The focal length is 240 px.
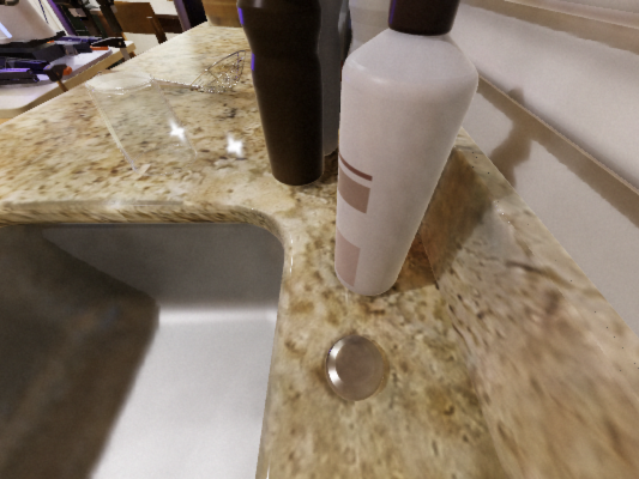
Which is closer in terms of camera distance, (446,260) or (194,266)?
(446,260)

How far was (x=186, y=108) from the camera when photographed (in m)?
0.481

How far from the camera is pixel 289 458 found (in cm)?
14.4

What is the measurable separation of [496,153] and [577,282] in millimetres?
104

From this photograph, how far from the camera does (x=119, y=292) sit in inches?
17.66

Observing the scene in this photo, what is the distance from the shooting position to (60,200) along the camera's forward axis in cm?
30.7

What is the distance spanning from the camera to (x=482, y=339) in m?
0.147

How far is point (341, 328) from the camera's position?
19.2 cm

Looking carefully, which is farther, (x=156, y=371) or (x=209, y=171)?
(x=156, y=371)

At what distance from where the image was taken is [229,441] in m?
0.339

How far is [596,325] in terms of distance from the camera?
85mm

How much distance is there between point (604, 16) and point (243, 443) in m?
0.484

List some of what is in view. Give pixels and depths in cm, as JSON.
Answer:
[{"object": "drinking glass", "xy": [128, 102], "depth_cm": 27.7}, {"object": "white bottle", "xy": [391, 181], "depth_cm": 11.3}, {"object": "wire skimmer strainer", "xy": [173, 84], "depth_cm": 53.1}, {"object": "black bottle", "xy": [279, 56], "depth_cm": 20.8}]

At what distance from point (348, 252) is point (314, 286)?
0.063 m

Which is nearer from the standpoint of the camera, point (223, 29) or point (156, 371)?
point (156, 371)

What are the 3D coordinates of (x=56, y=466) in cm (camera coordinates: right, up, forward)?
(-32.8, -28.8, 33.8)

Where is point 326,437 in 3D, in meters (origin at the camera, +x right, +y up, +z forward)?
(0.006, -0.124, 0.148)

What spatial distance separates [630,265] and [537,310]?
3.8 centimetres
